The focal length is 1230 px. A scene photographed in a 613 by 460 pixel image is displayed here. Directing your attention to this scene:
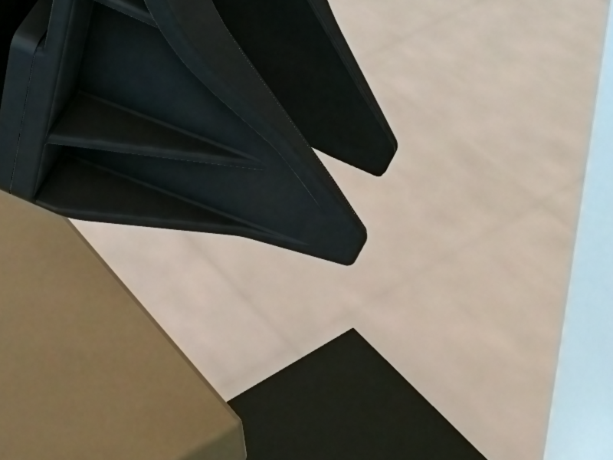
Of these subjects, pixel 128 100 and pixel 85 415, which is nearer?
pixel 128 100

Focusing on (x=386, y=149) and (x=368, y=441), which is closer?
(x=386, y=149)

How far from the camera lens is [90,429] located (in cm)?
34.5

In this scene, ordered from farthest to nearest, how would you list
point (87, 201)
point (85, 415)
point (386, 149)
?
point (85, 415), point (386, 149), point (87, 201)

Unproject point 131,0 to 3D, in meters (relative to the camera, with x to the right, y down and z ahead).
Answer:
(-0.034, -0.045, 0.240)

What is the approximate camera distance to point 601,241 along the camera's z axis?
20.8cm

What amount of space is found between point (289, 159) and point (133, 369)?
0.114m

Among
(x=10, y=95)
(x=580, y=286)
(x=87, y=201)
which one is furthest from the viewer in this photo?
(x=87, y=201)

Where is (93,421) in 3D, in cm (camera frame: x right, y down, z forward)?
(-6.0, 5.4, 34.7)

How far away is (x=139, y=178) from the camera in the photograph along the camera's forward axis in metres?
0.291

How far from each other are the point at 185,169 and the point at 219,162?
13 mm

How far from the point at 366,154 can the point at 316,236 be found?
3.5cm

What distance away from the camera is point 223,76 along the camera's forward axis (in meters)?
0.253

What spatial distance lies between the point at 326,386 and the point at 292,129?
842 mm

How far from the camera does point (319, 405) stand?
3.556 feet

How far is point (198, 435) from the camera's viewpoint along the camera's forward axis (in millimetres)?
342

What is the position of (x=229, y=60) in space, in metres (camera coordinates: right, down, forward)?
(-0.016, -0.035, 0.256)

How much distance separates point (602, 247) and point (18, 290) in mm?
226

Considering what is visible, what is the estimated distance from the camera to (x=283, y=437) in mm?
1061

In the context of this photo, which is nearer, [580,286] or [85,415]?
[580,286]

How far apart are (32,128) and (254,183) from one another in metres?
0.052

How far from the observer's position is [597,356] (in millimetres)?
224

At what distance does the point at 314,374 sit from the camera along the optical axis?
1.109 meters
